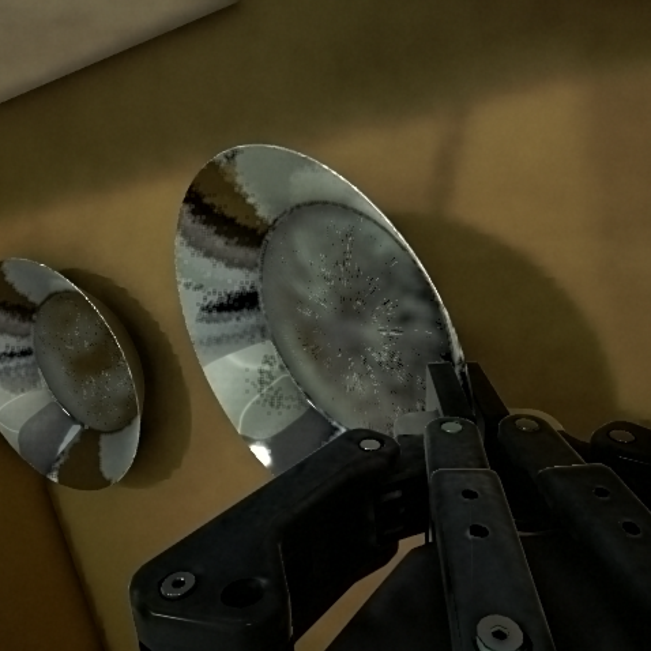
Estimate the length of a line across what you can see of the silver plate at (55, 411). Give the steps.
Actual size ~ 13.1 cm
Edges: (2, 260), (113, 483)
Size in pixels = sqrt((113 - 2)**2 + (483 - 260)**2) = 249 px
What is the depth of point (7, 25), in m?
0.197
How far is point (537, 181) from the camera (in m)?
0.190
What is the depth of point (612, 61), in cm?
17.1
